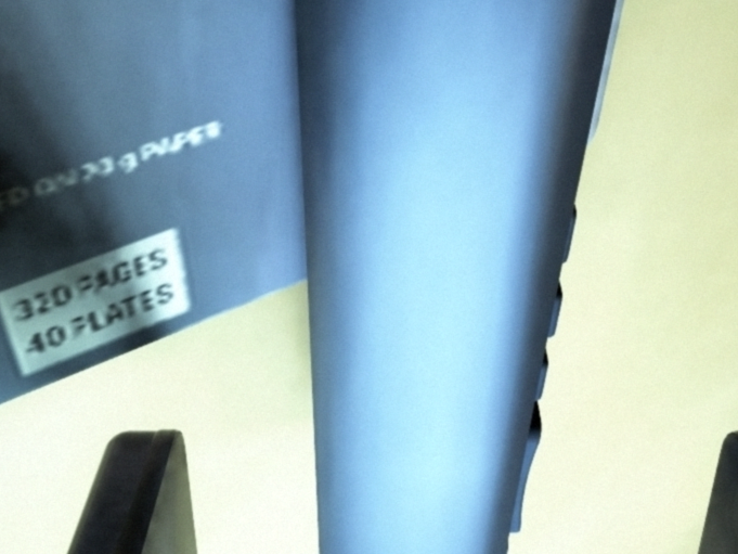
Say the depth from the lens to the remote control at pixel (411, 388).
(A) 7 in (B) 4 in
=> (B) 4 in
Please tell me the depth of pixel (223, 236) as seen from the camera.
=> 4 in
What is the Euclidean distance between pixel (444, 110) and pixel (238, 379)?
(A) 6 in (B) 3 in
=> (B) 3 in
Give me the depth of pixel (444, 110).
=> 3 in
